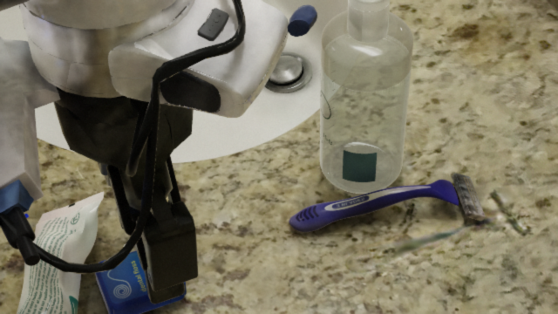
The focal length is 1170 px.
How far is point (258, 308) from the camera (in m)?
0.74
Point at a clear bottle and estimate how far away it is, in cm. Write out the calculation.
Pixel: (367, 74)
Edge pixels: (320, 101), (407, 102)
Apparent span = √((407 - 320)² + (102 - 101)²) = 87 px
True span ≈ 5.7 cm
Depth = focal length · true span / apparent span = 1170 · 5.7 / 87 = 76.7 cm
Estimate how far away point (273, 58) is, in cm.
57.1
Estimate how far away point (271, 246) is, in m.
0.78
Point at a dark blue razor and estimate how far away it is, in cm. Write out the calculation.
Pixel: (442, 192)
Edge pixels: (289, 220), (455, 191)
Apparent span = √((455 - 289)² + (220 - 191)²) = 169 px
True span ≈ 11.3 cm
Depth = focal length · true span / apparent span = 1170 · 11.3 / 169 = 78.2 cm
